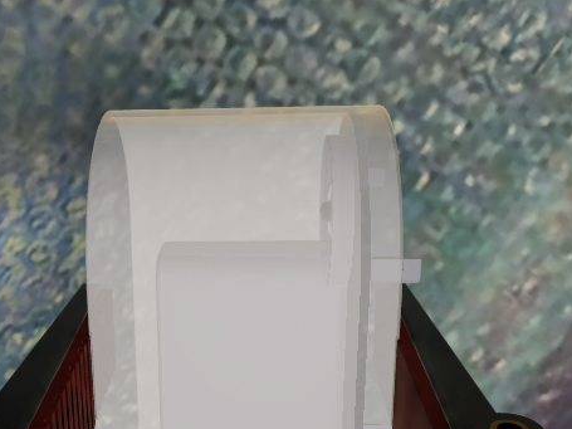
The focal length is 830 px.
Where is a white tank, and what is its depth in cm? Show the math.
Location: (301, 339)
Edges: (88, 320), (399, 320)
Span in the image = 399 - 88 = 311 px
Actual span ≈ 6.6 cm
Distance from the camera = focal length · actual span / span in the image = 830 · 6.6 / 311 = 17.6 cm
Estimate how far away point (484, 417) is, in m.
0.132
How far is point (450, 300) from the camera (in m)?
0.302
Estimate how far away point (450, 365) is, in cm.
16.1
